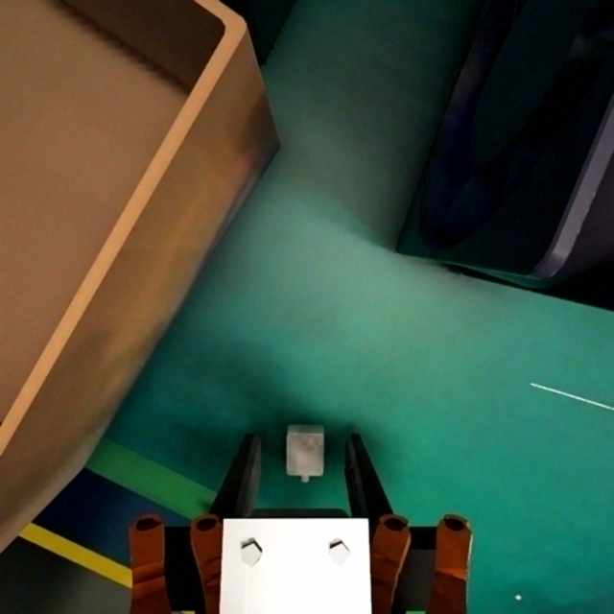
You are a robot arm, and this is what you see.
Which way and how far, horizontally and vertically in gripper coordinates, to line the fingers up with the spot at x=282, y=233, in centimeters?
left 1.0 cm and up 10.7 cm
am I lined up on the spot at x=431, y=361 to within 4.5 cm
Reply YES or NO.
NO
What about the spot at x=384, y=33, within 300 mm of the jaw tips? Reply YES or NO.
YES
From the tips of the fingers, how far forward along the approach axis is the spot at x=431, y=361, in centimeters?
1.6 cm
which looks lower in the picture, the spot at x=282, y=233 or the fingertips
the fingertips
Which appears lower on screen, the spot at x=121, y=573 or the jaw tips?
the spot at x=121, y=573
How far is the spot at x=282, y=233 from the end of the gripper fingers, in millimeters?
108 mm
